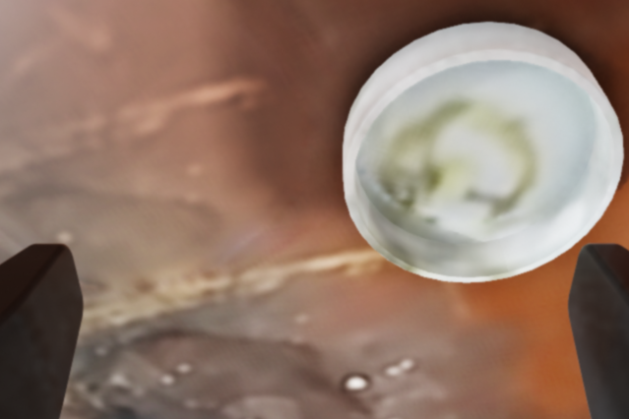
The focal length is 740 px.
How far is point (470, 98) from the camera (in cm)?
10.8
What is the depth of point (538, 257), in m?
0.116
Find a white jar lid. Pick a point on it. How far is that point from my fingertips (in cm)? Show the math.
Where the fingertips would meet: pixel (325, 279), depth ≈ 9.1 cm
White jar lid: pixel (538, 133), depth ≈ 11.1 cm
Ahead = object depth - fingertip depth = 11.1 - 9.1 = 2.0 cm
Right of the fingertips ≈ 3.2 cm
Down from the fingertips ≈ -2.1 cm
Straight-line distance = sqrt(ahead^2 + right^2 + down^2) = sqrt(2.0^2 + 3.2^2 + (-2.1)^2) = 4.3 cm
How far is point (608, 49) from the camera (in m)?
0.106
